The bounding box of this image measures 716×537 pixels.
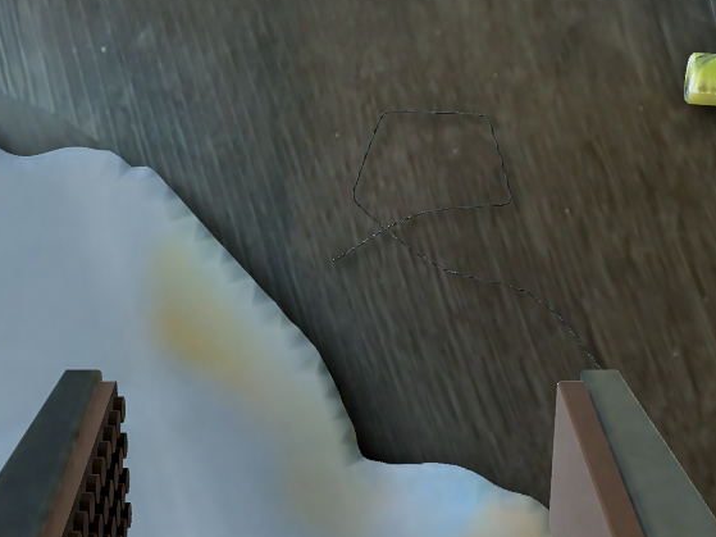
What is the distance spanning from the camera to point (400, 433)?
1.156 feet

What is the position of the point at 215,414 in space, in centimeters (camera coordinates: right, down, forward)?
(-3.5, 3.5, 34.8)

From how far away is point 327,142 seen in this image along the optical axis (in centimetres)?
37.8

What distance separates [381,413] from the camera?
0.354 m

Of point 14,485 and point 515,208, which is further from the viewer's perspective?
point 515,208

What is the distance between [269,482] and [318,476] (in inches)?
0.46

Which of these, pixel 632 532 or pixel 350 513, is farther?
pixel 350 513

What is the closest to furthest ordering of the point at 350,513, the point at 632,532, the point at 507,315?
the point at 632,532, the point at 350,513, the point at 507,315

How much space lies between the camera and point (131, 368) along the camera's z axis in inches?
14.03

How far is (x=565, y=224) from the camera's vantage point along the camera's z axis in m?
0.367

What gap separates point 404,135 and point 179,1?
74mm

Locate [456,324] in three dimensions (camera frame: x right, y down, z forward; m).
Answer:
(0.025, 0.014, 0.360)

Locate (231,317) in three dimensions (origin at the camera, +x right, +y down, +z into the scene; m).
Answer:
(-0.032, 0.012, 0.357)

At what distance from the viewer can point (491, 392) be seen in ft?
1.162

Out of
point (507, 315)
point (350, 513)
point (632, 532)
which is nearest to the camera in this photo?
point (632, 532)

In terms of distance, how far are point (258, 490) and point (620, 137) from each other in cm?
13.0

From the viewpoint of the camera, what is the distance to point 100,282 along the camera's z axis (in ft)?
1.195

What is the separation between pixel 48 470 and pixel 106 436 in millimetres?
15

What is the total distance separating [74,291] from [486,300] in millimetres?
104

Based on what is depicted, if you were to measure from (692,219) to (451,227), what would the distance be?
0.061 meters

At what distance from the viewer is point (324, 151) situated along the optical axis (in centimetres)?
37.8

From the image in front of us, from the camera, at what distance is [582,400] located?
16.7cm
